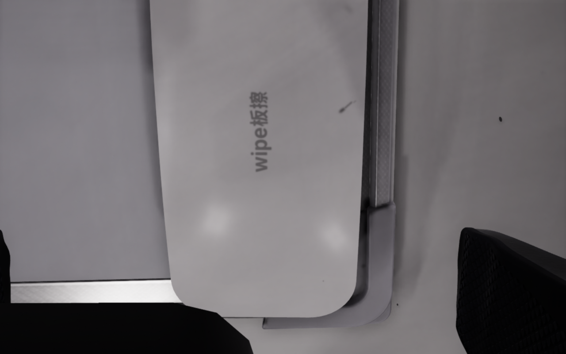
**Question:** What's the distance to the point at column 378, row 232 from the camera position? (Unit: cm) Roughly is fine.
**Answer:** 19 cm

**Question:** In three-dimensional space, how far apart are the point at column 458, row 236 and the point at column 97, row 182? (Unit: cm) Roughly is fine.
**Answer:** 14 cm

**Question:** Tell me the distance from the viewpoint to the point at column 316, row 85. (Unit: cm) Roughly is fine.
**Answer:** 15 cm

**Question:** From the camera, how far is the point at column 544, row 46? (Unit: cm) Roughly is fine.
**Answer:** 19 cm

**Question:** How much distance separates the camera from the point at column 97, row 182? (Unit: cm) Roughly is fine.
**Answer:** 19 cm

